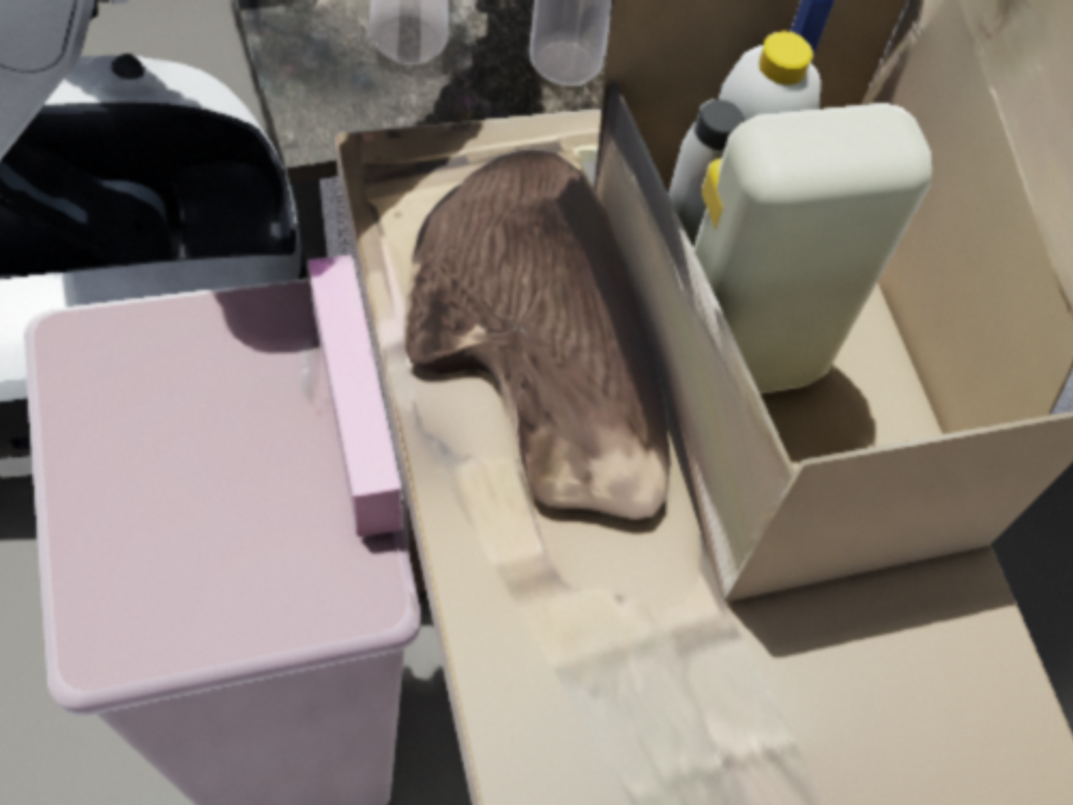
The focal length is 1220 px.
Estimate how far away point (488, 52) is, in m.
1.334
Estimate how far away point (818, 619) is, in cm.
102.2
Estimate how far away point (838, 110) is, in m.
0.875
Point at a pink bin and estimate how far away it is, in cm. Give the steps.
Location: (275, 496)
Edge pixels: (41, 589), (403, 532)
Apparent size = sqrt((403 - 41)^2 + (589 - 532)^2) = 366 px
Actual size ≈ 29.7 cm
Distance from the camera = focal length * actual size / apparent size = 1220 * 29.7 / 366 = 99.0 cm
